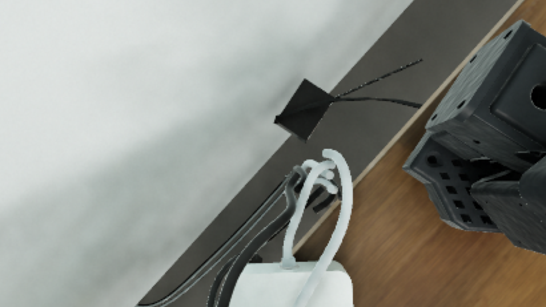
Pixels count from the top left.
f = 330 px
### How far is point (350, 142) from me, looking through this camera? Say it as you would aloud.
ninety-eight centimetres

### More than 30 centimetres between the camera and point (501, 180)?
no

### How far back from the lens is point (484, 246)? Say it as you would aloud.
twenty-two centimetres

### What's the distance from my viewpoint to point (530, 40)? Say it as you would aloud.
fourteen centimetres

### Quick one: depth of point (388, 173)? Say it as you would aloud.
twenty-three centimetres

